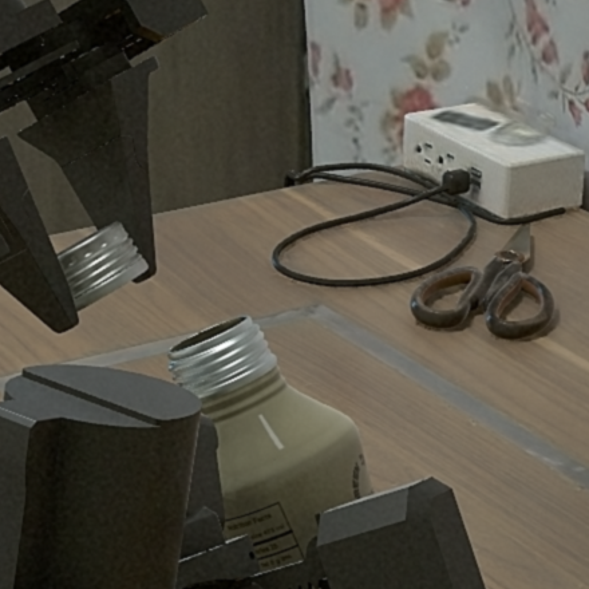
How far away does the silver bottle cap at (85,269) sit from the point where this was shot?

799 mm

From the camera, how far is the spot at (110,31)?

849 mm

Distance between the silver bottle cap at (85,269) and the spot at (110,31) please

102 mm

